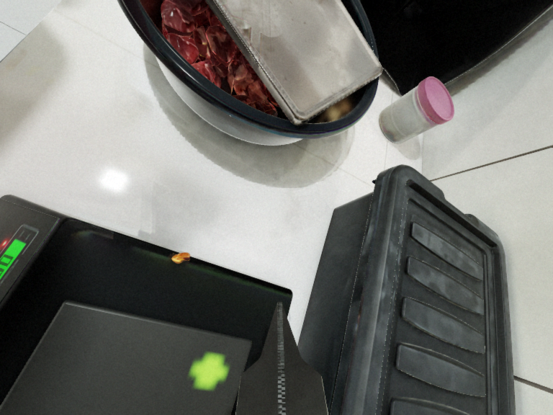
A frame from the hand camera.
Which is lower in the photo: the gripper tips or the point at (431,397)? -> the point at (431,397)
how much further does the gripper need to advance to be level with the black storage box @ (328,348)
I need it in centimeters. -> 8.9
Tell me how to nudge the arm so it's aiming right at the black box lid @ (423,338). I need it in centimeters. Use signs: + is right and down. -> 17.1, 15.7
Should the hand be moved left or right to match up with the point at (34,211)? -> left
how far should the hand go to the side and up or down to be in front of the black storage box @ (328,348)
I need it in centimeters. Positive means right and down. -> 6.3, 18.1
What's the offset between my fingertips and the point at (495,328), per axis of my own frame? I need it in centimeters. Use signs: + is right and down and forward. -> 31.8, 20.4, 13.1
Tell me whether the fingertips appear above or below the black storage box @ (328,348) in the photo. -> above
